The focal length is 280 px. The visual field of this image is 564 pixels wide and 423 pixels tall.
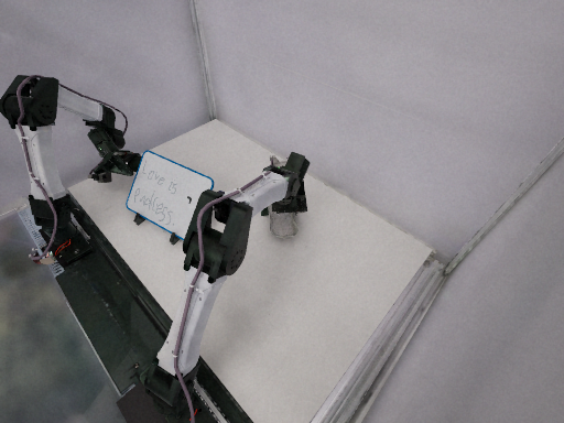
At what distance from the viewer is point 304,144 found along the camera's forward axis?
1.08m

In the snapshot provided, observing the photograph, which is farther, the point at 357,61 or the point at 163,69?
the point at 163,69

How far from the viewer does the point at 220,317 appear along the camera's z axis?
2.362ft

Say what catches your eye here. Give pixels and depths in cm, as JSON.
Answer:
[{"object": "whiteboard", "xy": [169, 208], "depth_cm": 87.6}]

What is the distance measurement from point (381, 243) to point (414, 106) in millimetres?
416

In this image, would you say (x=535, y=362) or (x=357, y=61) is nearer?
(x=535, y=362)

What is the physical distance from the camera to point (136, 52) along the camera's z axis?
1.02 m

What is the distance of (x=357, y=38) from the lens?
727 millimetres

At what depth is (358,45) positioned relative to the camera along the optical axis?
736 millimetres

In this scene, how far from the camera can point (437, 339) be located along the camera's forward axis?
484mm

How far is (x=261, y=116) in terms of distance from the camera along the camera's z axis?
117.0 centimetres

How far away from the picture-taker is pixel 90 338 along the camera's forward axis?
67.5 cm

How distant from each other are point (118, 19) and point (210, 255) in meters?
0.96

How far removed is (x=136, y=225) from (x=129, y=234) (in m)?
0.04

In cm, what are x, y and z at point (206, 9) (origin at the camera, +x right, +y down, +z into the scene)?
(-28.8, -77.0, 105.6)

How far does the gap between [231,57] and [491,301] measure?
1.14 m

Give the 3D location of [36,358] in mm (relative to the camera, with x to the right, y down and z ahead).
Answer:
(-571, 343, 646)
